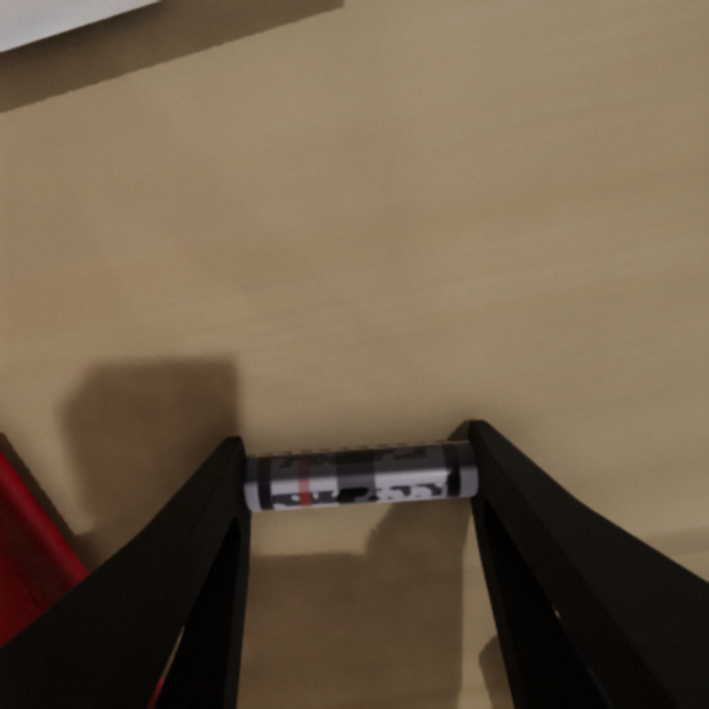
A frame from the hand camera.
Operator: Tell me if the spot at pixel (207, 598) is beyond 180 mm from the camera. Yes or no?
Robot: no
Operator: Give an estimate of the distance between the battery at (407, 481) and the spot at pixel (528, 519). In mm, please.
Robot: 30
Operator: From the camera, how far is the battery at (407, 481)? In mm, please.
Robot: 105
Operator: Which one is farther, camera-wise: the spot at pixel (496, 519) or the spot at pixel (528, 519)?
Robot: spot at pixel (496, 519)
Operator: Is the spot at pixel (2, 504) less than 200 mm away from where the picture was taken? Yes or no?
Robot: yes
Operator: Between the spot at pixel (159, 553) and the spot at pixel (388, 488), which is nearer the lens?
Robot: spot at pixel (159, 553)
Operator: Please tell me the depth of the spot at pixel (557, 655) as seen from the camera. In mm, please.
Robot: 90
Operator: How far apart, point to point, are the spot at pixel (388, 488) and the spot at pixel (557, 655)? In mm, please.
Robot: 37
